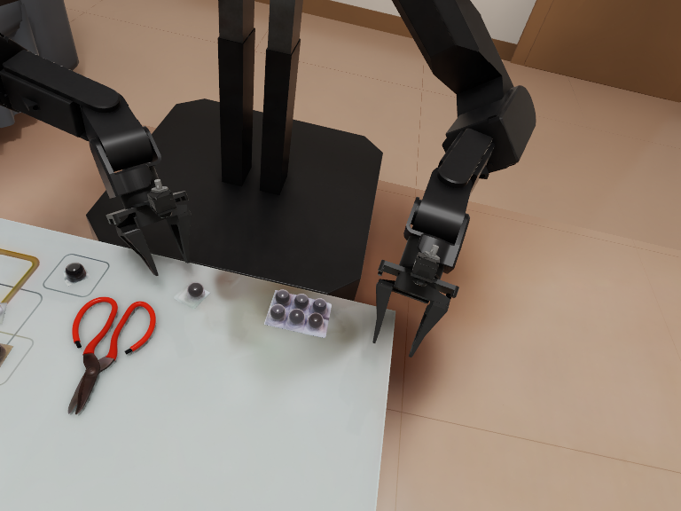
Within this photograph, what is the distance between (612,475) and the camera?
3.533 ft

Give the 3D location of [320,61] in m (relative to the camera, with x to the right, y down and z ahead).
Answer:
(-0.093, -0.903, 2.206)

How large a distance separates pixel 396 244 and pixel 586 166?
1.034m

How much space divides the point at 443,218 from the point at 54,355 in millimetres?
537

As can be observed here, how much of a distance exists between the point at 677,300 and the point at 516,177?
0.670 metres

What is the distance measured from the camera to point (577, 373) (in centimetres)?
125.3

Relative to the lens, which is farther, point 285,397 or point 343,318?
point 343,318

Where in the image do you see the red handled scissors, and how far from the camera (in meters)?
[90,377], 0.600 meters

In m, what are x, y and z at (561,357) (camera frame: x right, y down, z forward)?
(0.598, 0.275, 1.280)

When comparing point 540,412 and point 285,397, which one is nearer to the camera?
point 285,397

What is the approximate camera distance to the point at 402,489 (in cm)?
98.4

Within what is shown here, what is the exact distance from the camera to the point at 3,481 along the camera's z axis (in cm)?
51.7

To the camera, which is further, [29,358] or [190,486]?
[29,358]

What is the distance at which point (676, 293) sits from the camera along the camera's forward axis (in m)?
1.526

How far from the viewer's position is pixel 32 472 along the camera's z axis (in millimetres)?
527

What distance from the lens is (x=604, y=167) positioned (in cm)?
198.0

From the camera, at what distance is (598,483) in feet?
3.474

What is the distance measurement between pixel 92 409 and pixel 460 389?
0.846 meters
